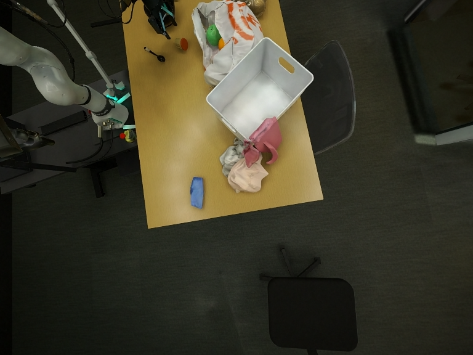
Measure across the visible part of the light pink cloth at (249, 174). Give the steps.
Actual size: about 18.6 cm
Edge pixels: (228, 182), (265, 169)
Apparent size = sqrt((265 - 228)^2 + (182 - 169)^2) = 39 px
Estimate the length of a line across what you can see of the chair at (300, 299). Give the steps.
Actual size: about 57.8 cm
Edge pixels: (267, 303), (354, 294)
Apparent size = sqrt((354 - 267)^2 + (303 - 294)^2) = 87 px
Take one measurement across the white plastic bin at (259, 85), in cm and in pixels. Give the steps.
Actual size: about 29.7 cm
Edge pixels: (234, 66), (283, 113)
Apparent size = sqrt((283 - 234)^2 + (113 - 66)^2) = 68 px
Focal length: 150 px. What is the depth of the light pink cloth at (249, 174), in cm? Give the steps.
Distance = focal length * actual size / apparent size = 150 * 18.6 / 39 = 71.5 cm
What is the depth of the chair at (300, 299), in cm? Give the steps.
Distance = focal length * actual size / apparent size = 150 * 57.8 / 87 = 99.7 cm
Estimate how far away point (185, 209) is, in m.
0.77
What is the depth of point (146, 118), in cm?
82.2
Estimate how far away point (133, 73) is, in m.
0.85
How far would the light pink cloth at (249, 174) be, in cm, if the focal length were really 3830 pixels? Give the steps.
Distance = focal length * actual size / apparent size = 3830 * 18.6 / 39 = 1826.6 cm
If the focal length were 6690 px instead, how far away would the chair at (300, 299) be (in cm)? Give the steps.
Distance = focal length * actual size / apparent size = 6690 * 57.8 / 87 = 4444.6 cm
